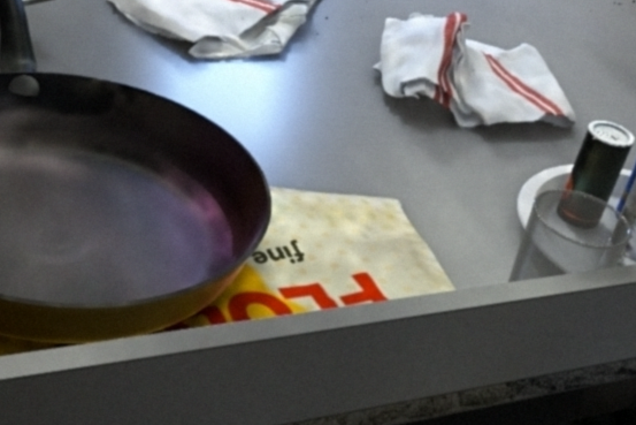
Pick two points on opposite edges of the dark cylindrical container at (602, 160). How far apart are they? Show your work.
Physical span ~ 4.0 cm
Edges: (578, 151), (622, 168)
Span in pixels = sqrt((622 - 578)**2 + (168 - 151)**2) = 47 px
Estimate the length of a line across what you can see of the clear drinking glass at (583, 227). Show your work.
Physical span ~ 7.6 cm
Edges: (522, 237), (627, 221)
Span in pixels = sqrt((627 - 522)**2 + (237 - 221)**2) = 106 px
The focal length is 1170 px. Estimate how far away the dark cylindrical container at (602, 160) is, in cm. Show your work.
Distance from the camera = focal length * physical span / span in pixels = 1170 * 4.0 / 47 = 99.6 cm
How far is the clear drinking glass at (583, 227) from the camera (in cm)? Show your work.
Distance from the camera = focal length * physical span / span in pixels = 1170 * 7.6 / 106 = 83.9 cm
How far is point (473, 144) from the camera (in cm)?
114.8
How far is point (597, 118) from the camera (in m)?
1.250
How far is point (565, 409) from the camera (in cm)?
87.6
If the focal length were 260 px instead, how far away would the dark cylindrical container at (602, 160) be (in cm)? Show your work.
Distance from the camera = focal length * physical span / span in pixels = 260 * 4.0 / 47 = 22.1 cm
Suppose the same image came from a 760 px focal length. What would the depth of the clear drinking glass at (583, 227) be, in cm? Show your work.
Distance from the camera = focal length * physical span / span in pixels = 760 * 7.6 / 106 = 54.5 cm
